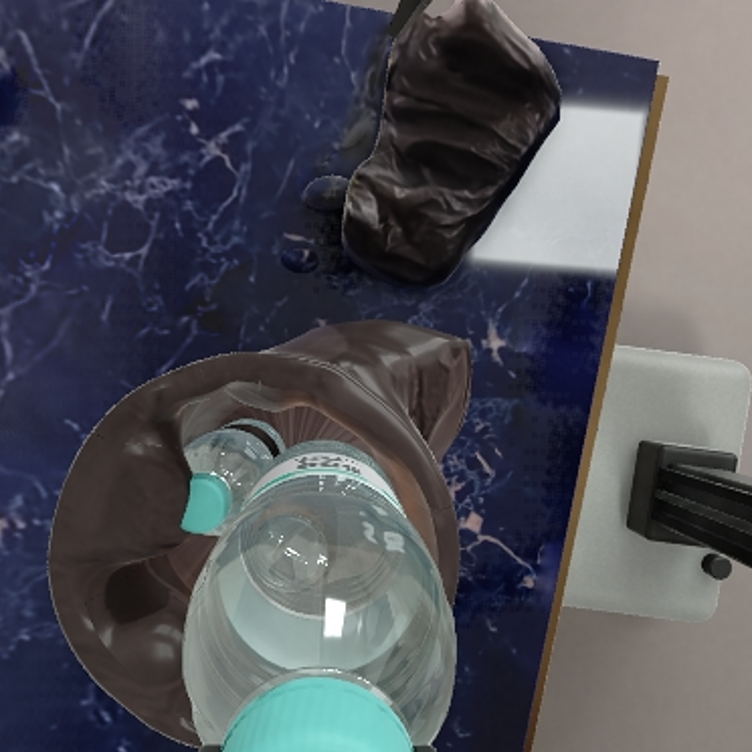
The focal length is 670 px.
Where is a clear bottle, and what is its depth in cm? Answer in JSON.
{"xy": [306, 591], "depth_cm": 12.6}
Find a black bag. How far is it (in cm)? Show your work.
Location: (465, 110)
Edges: (356, 264), (513, 24)
Apparent span = sqrt((513 - 356)^2 + (264 - 24)^2) = 287 px
Physical span: about 22.8 cm
Distance from the camera = focal length * physical span / apparent span = 670 * 22.8 / 287 = 53.2 cm
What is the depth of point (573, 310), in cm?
57.0
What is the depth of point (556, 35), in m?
1.31
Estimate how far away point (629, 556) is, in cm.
116.2
